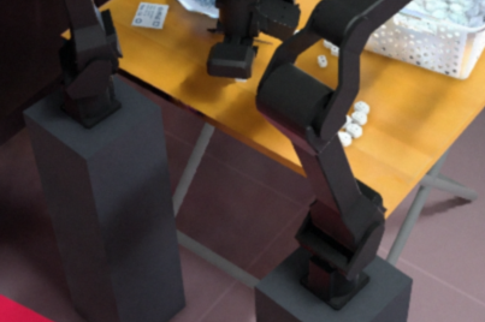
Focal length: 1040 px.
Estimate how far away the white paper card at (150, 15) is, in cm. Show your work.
Actual size ≈ 4.7 cm
Edge pixels: (136, 13), (164, 17)
Size in the image = √((164 − 136)² + (17 − 13)²) = 28 px
Distance = focal length × actual size ÷ size in the image = 1040 × 4.7 ÷ 28 = 174.6 cm
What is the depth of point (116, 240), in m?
1.585
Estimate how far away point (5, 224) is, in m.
1.991
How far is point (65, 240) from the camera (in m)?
1.676
